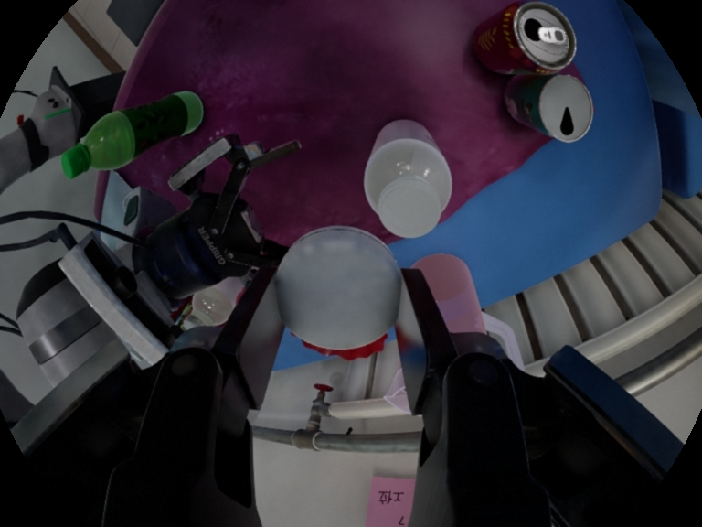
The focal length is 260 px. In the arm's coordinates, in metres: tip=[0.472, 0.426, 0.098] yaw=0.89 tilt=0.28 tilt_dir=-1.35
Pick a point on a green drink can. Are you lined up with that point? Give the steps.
Green drink can: at (555, 101)
Going straight down, the gripper lands at: (375, 171)
Offset right in the picture ≈ 0.150 m
Offset up in the picture ≈ 0.075 m
Picture right, in the arm's axes = (cos(yaw), sin(yaw)) = (cos(0.89), sin(0.89)) = (0.629, 0.777)
Picture up, in the arm's axes = (-sin(yaw), cos(yaw)) = (-0.777, 0.629)
Move = offset right × picture right + offset up × picture up = 0.150 × (0.629, 0.777) + 0.075 × (-0.777, 0.629) = (0.036, 0.164) m
Target = tip + move = (0.472, 0.426) + (0.036, 0.164) = (0.508, 0.590) m
Length of the move = √(0.036² + 0.164²) = 0.168 m
Lined up (within 0.02 m)? 0.168 ≥ 0.02, so no
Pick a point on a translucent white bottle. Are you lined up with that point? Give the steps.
Translucent white bottle: at (416, 172)
Going straight down, the gripper lands at: (375, 171)
Offset right in the picture ≈ 0.027 m
Offset up in the picture ≈ 0.005 m
Picture right, in the arm's axes = (cos(yaw), sin(yaw)) = (cos(0.89), sin(0.89)) = (0.629, 0.777)
Picture up, in the arm's axes = (-sin(yaw), cos(yaw)) = (-0.777, 0.629)
Move = offset right × picture right + offset up × picture up = 0.027 × (0.629, 0.777) + 0.005 × (-0.777, 0.629) = (0.013, 0.024) m
Target = tip + move = (0.472, 0.426) + (0.013, 0.024) = (0.485, 0.450) m
Length of the move = √(0.013² + 0.024²) = 0.027 m
Lined up (within 0.02 m)? 0.027 ≥ 0.02, so no
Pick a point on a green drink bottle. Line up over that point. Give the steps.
Green drink bottle: at (107, 138)
Going straight down, the gripper lands at: (375, 171)
Offset right in the picture ≈ -0.254 m
Offset up in the picture ≈ 0.055 m
Picture right, in the arm's axes = (cos(yaw), sin(yaw)) = (cos(0.89), sin(0.89)) = (0.629, 0.777)
Picture up, in the arm's axes = (-sin(yaw), cos(yaw)) = (-0.777, 0.629)
Move = offset right × picture right + offset up × picture up = -0.254 × (0.629, 0.777) + 0.055 × (-0.777, 0.629) = (-0.203, -0.163) m
Target = tip + move = (0.472, 0.426) + (-0.203, -0.163) = (0.269, 0.263) m
Length of the move = √((-0.203)² + (-0.163)²) = 0.260 m
Lined up before the move (within 0.02 m)? 0.260 ≥ 0.02, so no
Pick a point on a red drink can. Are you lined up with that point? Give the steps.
Red drink can: at (522, 38)
Going straight down, the gripper lands at: (375, 171)
Offset right in the picture ≈ 0.102 m
Offset up in the picture ≈ 0.114 m
Picture right, in the arm's axes = (cos(yaw), sin(yaw)) = (cos(0.89), sin(0.89)) = (0.629, 0.777)
Picture up, in the arm's axes = (-sin(yaw), cos(yaw)) = (-0.777, 0.629)
Move = offset right × picture right + offset up × picture up = 0.102 × (0.629, 0.777) + 0.114 × (-0.777, 0.629) = (-0.024, 0.151) m
Target = tip + move = (0.472, 0.426) + (-0.024, 0.151) = (0.448, 0.577) m
Length of the move = √((-0.024)² + 0.151²) = 0.153 m
Lined up (within 0.02 m)? 0.153 ≥ 0.02, so no
